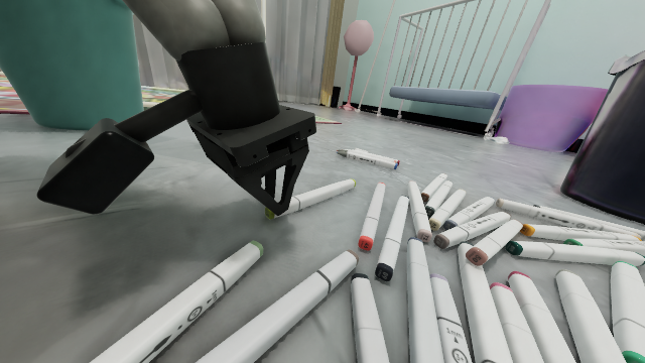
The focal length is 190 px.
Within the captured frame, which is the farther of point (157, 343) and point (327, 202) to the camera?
point (327, 202)

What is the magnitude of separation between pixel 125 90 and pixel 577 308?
0.74 metres

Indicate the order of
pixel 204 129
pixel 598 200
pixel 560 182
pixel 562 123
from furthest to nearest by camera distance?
pixel 562 123 > pixel 560 182 > pixel 598 200 > pixel 204 129

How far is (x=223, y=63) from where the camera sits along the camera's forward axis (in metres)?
0.11

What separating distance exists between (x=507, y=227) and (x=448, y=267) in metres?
0.10

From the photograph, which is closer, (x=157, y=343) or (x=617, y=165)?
(x=157, y=343)

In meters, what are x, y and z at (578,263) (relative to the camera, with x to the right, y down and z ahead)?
(0.275, 0.088, 0.205)

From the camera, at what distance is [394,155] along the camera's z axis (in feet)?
1.76

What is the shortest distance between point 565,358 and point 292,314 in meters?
0.15

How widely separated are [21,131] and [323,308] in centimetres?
61.8

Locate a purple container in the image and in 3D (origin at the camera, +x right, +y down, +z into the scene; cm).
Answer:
[557,120], at (121.4, -31.4, 98.8)

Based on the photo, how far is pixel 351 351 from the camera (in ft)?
0.35

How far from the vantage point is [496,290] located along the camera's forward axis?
0.14 m

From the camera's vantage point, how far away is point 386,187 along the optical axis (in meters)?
0.33

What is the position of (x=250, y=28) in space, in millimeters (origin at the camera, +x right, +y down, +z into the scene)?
(-44, -92, 116)

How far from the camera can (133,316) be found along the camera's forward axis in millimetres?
111

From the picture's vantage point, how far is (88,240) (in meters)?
0.15

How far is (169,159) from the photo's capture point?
0.32 meters

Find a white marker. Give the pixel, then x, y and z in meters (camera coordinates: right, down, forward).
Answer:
(597, 350), at (0.161, 0.099, 0.112)
